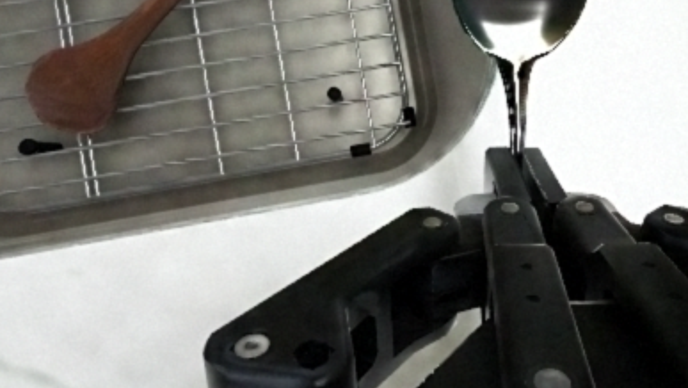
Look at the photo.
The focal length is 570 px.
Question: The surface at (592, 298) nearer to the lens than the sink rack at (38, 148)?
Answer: Yep

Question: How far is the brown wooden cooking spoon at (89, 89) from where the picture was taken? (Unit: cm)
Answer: Around 46.4 cm

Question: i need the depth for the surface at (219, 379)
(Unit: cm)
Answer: Around 8.9 cm

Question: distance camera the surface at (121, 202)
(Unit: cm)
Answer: Around 50.4 cm

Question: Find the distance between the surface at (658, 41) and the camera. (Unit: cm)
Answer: Around 21.7 cm

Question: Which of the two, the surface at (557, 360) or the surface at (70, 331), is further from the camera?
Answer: The surface at (70, 331)

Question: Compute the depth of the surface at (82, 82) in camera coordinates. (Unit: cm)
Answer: Around 46.4 cm

